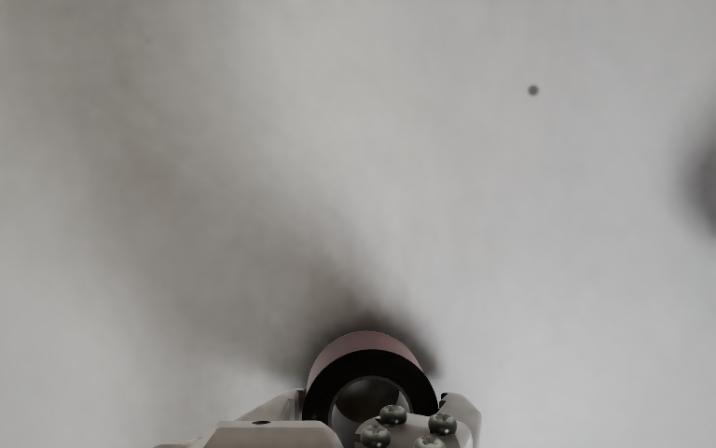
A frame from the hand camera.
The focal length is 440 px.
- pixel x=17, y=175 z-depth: 7 inches
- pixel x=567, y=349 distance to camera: 7 inches
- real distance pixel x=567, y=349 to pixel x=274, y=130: 6 inches
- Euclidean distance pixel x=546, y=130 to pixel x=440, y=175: 2 inches
